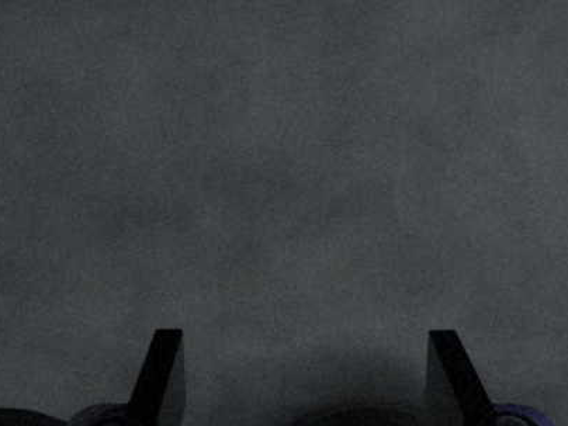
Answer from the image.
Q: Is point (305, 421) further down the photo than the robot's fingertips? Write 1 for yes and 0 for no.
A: 1.
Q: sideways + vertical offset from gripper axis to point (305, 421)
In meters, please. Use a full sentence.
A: The sideways and vertical offset from the gripper's axis to point (305, 421) is 0.008m right and 0.179m down.
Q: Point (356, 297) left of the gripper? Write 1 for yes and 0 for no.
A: 0
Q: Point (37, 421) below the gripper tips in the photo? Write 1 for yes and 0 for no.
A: 1.
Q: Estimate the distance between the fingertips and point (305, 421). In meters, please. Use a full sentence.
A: Point (305, 421) is located 0.286m from the end effector's fingertips.
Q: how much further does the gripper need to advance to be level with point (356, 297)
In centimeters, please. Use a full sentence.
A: In the gripper's forward direction, the gap from the tips to point (356, 297) measures 24.0cm.
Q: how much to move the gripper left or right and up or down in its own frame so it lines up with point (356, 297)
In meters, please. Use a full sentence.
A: The in-plane displacement from the gripper axis to point (356, 297) amounts to 0.040m right and 0.100m down.
